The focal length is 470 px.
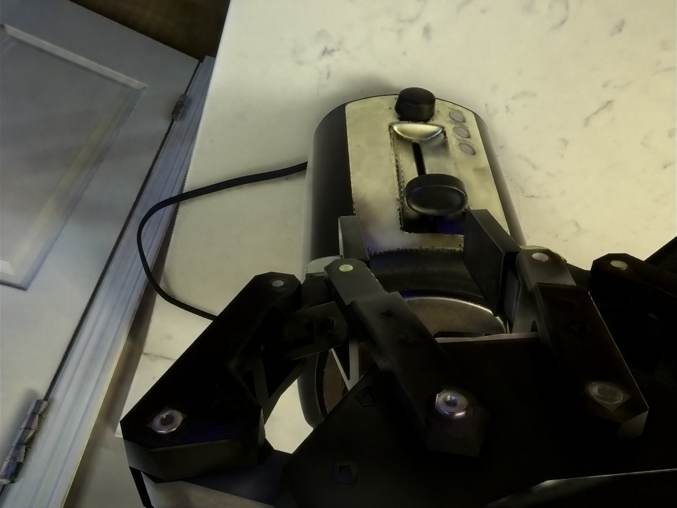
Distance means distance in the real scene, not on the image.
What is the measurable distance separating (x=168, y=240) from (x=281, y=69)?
0.545 metres

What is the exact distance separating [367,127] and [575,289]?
24.9 cm

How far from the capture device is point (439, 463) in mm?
74

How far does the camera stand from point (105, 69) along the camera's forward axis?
104.9 centimetres

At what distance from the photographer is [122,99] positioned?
1.020m

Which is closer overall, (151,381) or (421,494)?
(421,494)

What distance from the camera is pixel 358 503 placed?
69mm

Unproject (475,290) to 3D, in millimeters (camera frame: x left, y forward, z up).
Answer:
(-75, 257, -20)

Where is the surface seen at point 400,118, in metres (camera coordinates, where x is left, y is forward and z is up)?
(-0.044, 0.336, 0.097)

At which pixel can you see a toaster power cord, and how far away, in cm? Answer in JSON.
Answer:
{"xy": [272, 176], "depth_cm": 42.3}

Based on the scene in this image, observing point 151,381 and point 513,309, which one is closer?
point 513,309

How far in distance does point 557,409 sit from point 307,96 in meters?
0.341

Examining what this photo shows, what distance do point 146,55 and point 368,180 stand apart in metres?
1.075

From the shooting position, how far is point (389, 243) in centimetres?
25.4

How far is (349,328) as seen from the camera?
0.110 metres

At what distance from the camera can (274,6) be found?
1.090 feet

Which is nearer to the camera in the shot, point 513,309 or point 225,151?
point 513,309

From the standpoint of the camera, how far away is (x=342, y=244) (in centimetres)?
14.7
